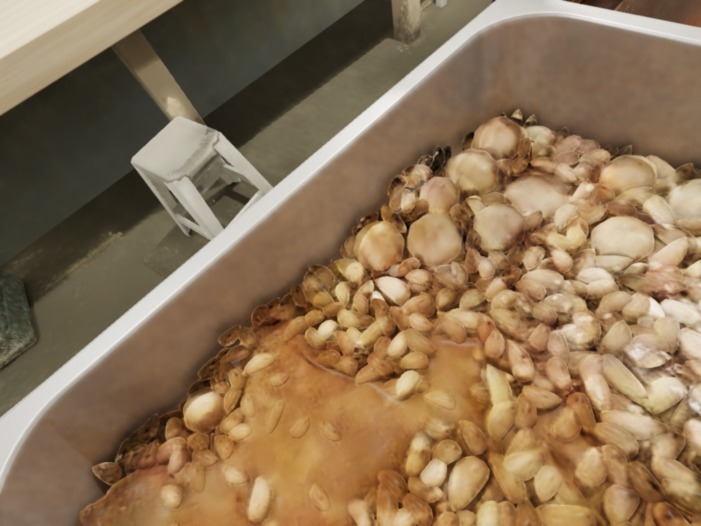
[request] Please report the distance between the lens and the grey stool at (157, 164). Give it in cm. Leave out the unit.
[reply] 114.9
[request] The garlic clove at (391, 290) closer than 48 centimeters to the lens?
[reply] Yes
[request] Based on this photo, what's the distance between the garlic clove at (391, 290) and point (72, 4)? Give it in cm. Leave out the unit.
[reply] 141.9
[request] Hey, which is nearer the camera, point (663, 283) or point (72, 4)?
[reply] point (663, 283)
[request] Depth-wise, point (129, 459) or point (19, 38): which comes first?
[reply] point (129, 459)
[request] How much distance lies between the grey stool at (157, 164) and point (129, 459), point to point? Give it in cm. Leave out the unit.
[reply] 116.3
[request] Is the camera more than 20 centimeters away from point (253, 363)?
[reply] Yes
